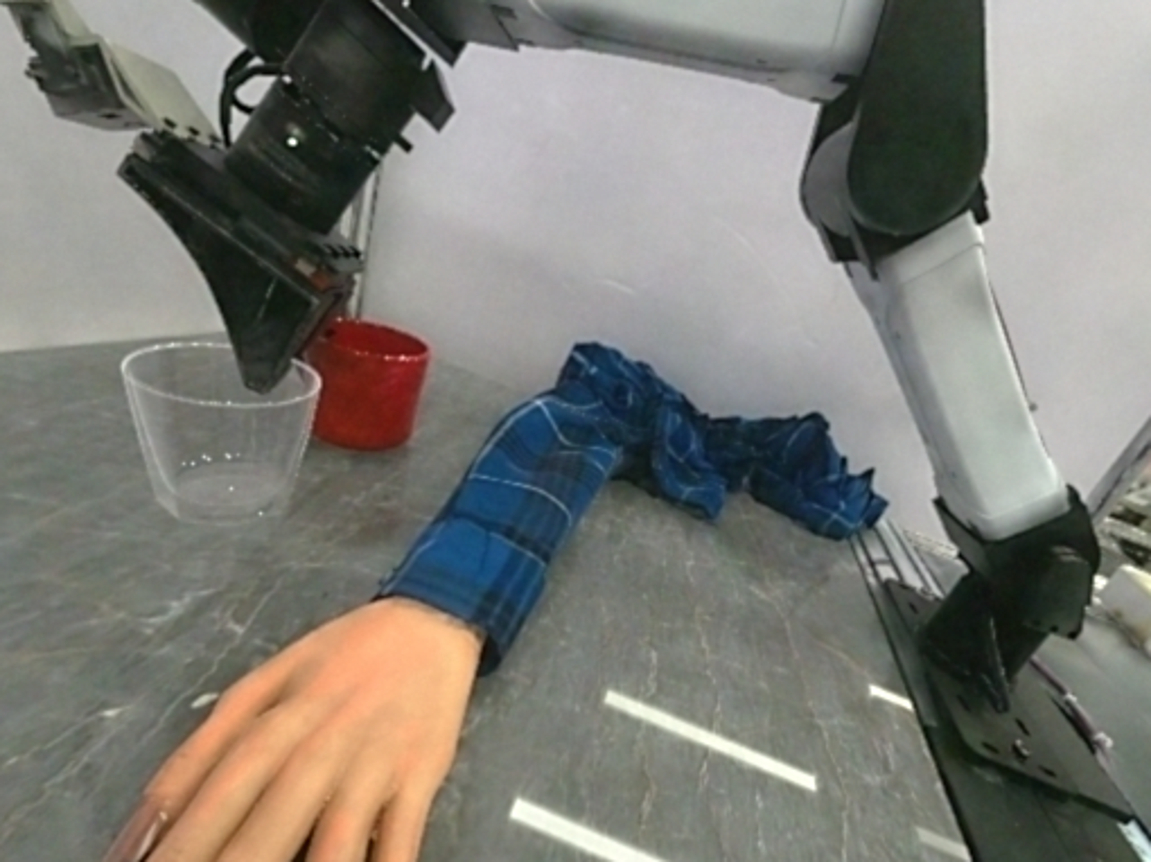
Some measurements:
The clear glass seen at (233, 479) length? 0.110 metres.
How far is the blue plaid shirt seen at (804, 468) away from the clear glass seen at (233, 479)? 0.511 metres.
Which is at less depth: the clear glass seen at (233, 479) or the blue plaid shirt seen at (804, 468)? The clear glass.
